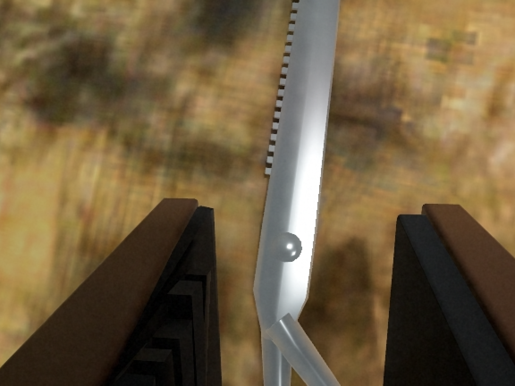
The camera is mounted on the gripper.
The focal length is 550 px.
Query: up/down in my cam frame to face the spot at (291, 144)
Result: up
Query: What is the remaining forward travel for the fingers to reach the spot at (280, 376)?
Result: 1.4 cm
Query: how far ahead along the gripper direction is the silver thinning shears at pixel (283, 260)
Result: 2.1 cm
